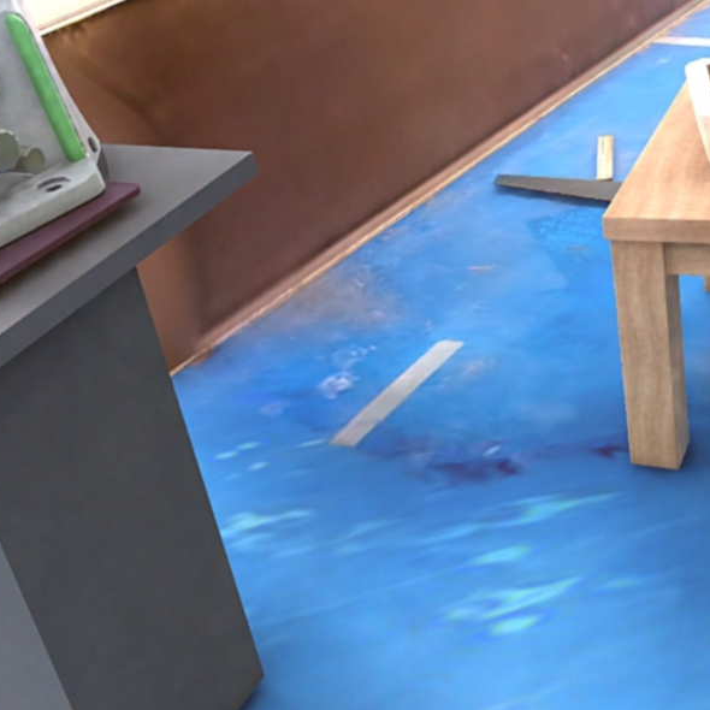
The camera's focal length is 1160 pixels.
The spot at pixel 317,200 or the spot at pixel 556,327: which one is farther away from the camera?
Options: the spot at pixel 317,200 | the spot at pixel 556,327
the spot at pixel 317,200
Taking the spot at pixel 660,462 as the closer one, how much farther is the spot at pixel 244,65?
Options: 13.4 centimeters | 41.3 centimeters | 23.5 centimeters | 7.6 centimeters
23.5 centimeters
camera distance: the spot at pixel 10,603 less than the hand saw at 571,189?
Options: Yes | No
Yes
Let me check the distance from the hand saw at 571,189 to the spot at pixel 17,288.
Options: 148.1 centimeters | 85.2 centimeters
85.2 centimeters
